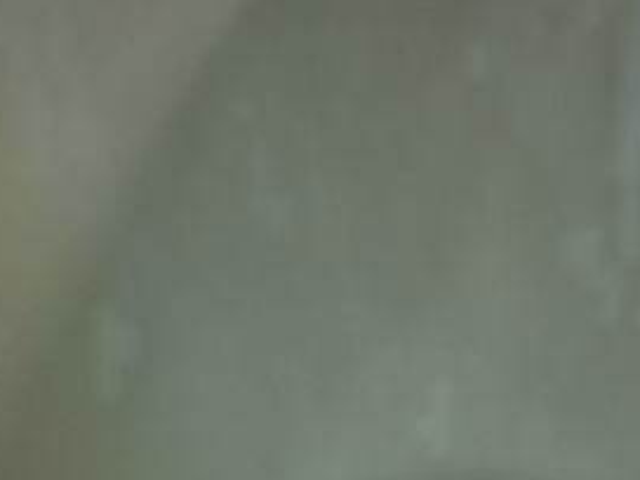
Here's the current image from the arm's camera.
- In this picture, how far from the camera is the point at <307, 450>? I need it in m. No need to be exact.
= 0.15
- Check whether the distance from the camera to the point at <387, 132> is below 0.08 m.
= No.
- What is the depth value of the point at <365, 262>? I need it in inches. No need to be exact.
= 5
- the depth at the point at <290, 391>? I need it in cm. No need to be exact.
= 15
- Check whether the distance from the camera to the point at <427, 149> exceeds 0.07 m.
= Yes.
